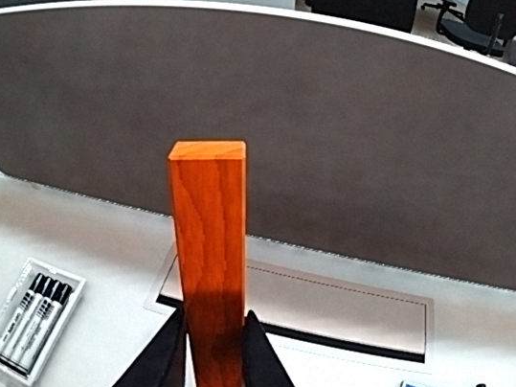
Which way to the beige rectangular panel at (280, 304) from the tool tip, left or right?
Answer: right
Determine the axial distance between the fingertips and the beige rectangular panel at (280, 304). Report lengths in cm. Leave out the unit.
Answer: 28.6
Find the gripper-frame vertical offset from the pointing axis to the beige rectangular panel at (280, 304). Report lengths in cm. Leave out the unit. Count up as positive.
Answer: -25.9
